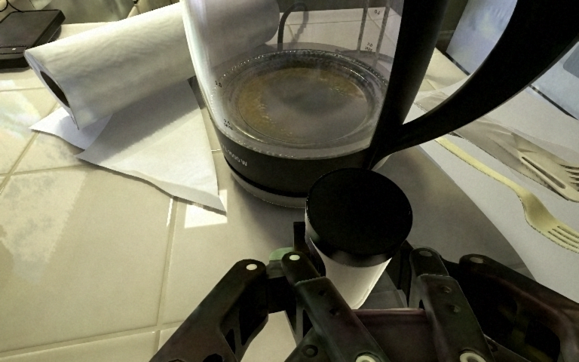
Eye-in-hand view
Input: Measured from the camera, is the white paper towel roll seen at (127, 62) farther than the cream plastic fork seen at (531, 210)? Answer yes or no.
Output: Yes.
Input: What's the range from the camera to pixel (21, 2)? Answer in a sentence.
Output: The estimated depth of pixel (21, 2) from the camera is 61.5 centimeters.
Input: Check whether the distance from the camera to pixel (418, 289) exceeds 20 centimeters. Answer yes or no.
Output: No.
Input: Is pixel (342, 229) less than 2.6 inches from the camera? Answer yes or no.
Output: No.
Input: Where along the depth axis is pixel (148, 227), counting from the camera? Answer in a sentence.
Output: Along the camera's viewing axis, pixel (148, 227) is 21.8 centimeters out.
